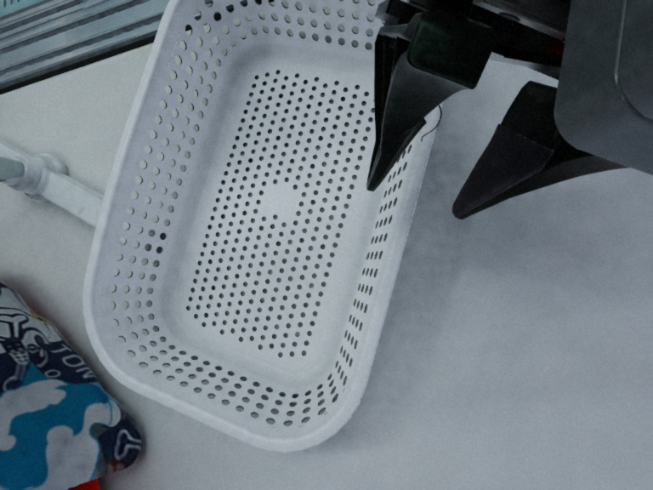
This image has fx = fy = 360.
Input: Compute the depth of point (138, 179) in camera coordinates.
Output: around 0.403 m
Input: Not the pixel distance, the real one: how far is point (523, 293) from the white plastic basket at (227, 115)?
Output: around 0.333 m
Input: Point (523, 293) or the white plastic basket at (227, 115): which one is farther away from the camera?
Output: the white plastic basket at (227, 115)
Input: Could you work out the distance between point (139, 247) and point (147, 219)?
Output: around 0.026 m
Input: Depth to point (264, 414), please.
Output: around 0.286 m
